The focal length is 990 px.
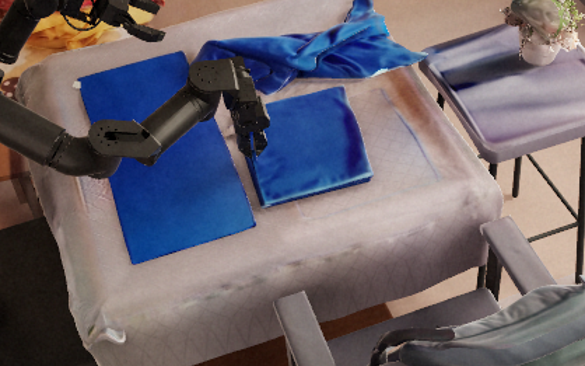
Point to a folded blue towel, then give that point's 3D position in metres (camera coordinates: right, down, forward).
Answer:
(314, 128), at (0.053, -0.133, 2.405)

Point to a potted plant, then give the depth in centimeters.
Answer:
(536, 9), 239.2 centimeters

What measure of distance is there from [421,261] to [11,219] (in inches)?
64.60

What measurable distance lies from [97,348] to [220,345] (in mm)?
285

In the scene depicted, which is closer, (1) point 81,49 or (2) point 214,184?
(2) point 214,184

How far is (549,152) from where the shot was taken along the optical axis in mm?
3335

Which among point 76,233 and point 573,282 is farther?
point 573,282

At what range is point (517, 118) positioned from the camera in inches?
95.26

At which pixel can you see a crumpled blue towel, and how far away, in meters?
(283, 63), 2.535 meters

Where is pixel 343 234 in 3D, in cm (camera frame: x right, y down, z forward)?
(11.3, 11.4, 218.2)

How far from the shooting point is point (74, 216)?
2.285 m

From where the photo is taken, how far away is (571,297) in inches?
66.10

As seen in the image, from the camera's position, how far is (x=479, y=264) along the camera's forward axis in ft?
7.742

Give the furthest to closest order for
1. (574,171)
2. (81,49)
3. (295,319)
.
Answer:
(574,171), (81,49), (295,319)

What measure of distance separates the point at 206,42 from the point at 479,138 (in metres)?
0.773

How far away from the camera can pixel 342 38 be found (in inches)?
100.98

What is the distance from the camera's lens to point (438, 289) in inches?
116.85

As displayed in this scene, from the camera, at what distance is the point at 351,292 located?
7.413 ft

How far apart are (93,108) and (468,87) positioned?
0.958 m

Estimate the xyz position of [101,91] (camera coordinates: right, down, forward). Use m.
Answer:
(-0.498, -0.237, 2.593)
